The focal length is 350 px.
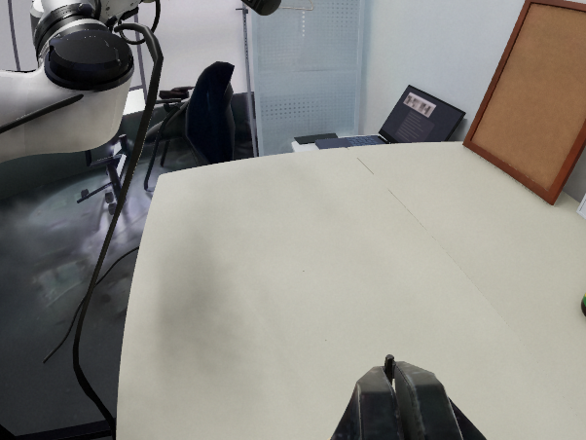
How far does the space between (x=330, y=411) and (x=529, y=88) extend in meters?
0.712

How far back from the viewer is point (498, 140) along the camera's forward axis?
0.649 meters

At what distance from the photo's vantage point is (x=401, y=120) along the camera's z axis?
1.165 m

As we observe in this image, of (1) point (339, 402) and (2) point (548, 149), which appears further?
(2) point (548, 149)

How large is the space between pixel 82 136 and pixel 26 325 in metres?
1.810

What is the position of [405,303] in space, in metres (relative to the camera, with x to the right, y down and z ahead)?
(0.118, 0.087, 0.344)

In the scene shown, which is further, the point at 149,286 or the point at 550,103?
the point at 550,103

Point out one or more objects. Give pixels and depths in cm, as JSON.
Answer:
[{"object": "brown framed cork board", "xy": [564, 45], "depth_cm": 48.4}]

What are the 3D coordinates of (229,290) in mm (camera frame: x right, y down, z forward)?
(-73, 77, 381)

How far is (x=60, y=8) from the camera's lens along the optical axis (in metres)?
0.213

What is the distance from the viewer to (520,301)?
0.329 m

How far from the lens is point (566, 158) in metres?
0.482

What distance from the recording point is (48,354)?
1.225 meters

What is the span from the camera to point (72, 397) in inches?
41.23

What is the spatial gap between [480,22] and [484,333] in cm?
86.9

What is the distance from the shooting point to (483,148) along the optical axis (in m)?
0.690

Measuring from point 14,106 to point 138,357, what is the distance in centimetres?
25.4

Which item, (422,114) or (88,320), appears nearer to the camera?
(422,114)
